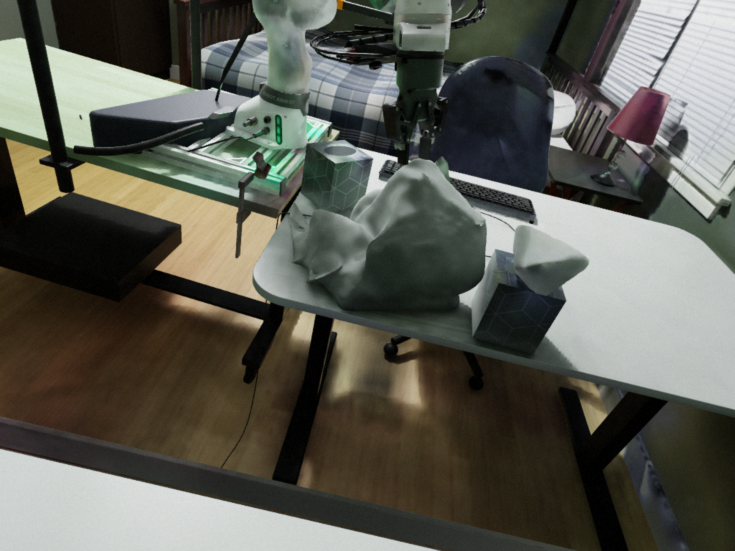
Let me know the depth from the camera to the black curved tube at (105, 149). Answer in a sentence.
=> Seen from the camera, the black curved tube at (105, 149) lies at a depth of 97.9 cm.
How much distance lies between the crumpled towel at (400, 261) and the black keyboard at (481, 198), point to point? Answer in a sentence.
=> The distance from the crumpled towel at (400, 261) to the black keyboard at (481, 198) is 58.4 cm.
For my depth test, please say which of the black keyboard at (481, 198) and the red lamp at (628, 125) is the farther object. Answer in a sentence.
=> Of the black keyboard at (481, 198) and the red lamp at (628, 125), the more remote from the camera is the red lamp.
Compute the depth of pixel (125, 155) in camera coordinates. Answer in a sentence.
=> From the look of it, pixel (125, 155) is 107.7 cm from the camera.
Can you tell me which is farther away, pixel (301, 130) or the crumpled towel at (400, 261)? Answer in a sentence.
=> Comparing pixel (301, 130) with the crumpled towel at (400, 261), the object at greater depth is pixel (301, 130).
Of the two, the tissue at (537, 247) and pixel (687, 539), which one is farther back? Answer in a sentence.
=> Between the tissue at (537, 247) and pixel (687, 539), the one lying at greater depth is pixel (687, 539).
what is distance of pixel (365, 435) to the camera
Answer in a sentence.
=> Relative to the camera, pixel (365, 435) sits at a depth of 142.3 cm.
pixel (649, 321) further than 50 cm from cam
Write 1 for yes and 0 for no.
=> 1
